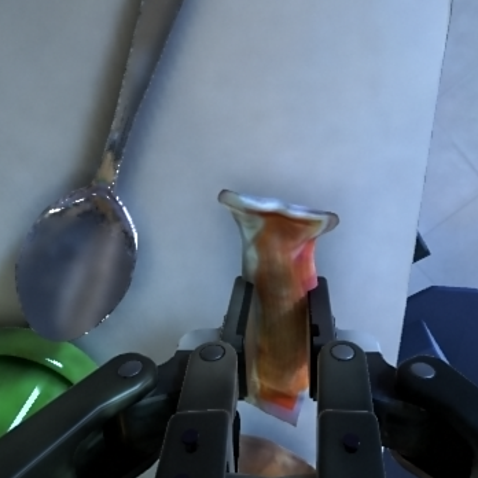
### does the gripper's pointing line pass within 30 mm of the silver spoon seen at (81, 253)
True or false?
False

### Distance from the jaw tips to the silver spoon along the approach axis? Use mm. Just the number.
11

